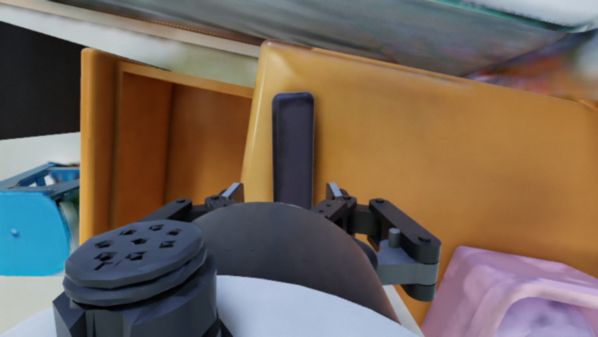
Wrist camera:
> What's the straight-line gap from fingertip to the dark glasses case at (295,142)?
5.5 cm.
> To grab the spot at (258,46), do I steer left or right?
Left.
> up or down, tool frame, gripper line to the spot at (303,115), how far
Up: 6.0 cm.
> how much the gripper must go left-right, up-down and front-back for touching the spot at (552,23)?
Right: 22.8 cm, up: 13.8 cm, forward: 5.0 cm.
